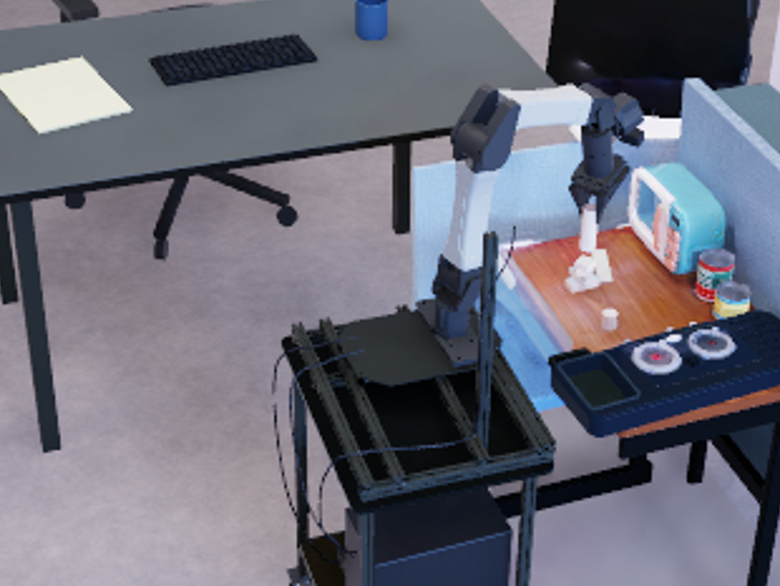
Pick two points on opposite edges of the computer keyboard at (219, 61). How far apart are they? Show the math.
Actual size: about 35.3 cm
Opposite edges: (156, 72), (306, 47)
Apparent size = sqrt((306 - 156)^2 + (72 - 47)^2) = 152 px
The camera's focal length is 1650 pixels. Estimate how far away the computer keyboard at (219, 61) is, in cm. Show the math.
Distance from the camera = focal length * actual size / apparent size = 1650 * 35.3 / 152 = 383.2 cm
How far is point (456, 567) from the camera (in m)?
2.91
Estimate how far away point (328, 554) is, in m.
3.26
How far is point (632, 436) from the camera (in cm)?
287.4
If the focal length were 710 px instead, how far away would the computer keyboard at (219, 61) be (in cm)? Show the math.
Distance from the camera = focal length * actual size / apparent size = 710 * 35.3 / 152 = 164.9 cm
